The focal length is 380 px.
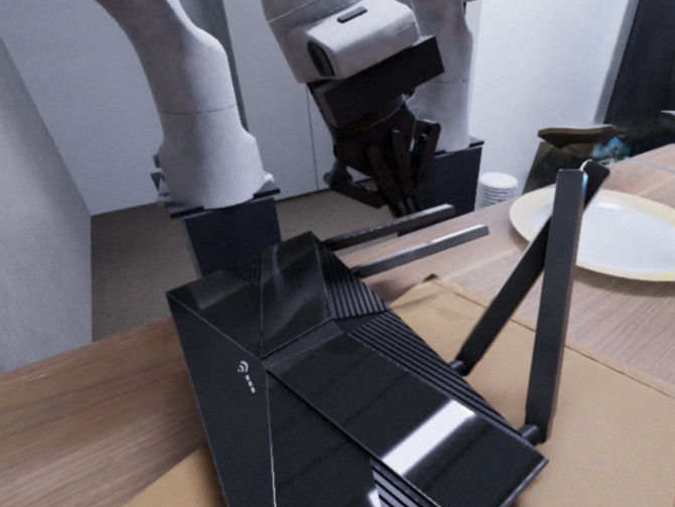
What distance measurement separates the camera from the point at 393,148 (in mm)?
350

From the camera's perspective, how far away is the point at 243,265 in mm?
338

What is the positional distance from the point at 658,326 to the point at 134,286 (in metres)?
2.12

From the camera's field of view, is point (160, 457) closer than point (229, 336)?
No

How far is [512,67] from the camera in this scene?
1.47m

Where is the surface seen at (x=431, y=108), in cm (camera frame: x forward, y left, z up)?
(78.5, -20.8, 30.8)

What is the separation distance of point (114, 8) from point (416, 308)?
502 millimetres

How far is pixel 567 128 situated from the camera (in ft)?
5.11

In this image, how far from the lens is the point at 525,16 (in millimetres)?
1386

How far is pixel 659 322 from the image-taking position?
1.106 ft

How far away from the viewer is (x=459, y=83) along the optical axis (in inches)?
29.69

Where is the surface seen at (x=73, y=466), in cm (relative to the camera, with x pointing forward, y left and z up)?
(29.3, 17.5, -14.5)

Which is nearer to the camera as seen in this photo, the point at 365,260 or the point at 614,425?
the point at 614,425

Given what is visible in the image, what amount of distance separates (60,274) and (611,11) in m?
2.59

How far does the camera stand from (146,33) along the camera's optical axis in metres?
0.52

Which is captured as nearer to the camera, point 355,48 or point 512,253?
point 355,48

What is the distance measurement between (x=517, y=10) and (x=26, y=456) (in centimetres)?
175.1
